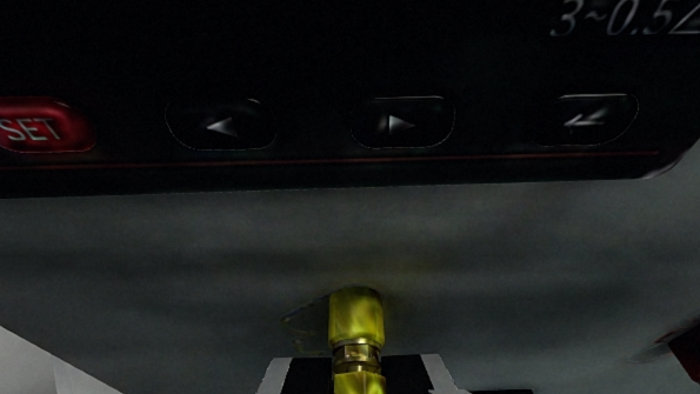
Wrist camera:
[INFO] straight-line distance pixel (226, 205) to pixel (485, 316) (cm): 7.9
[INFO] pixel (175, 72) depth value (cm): 3.3
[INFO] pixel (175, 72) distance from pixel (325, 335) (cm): 8.9
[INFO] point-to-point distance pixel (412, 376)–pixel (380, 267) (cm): 2.4
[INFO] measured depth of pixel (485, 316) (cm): 9.4
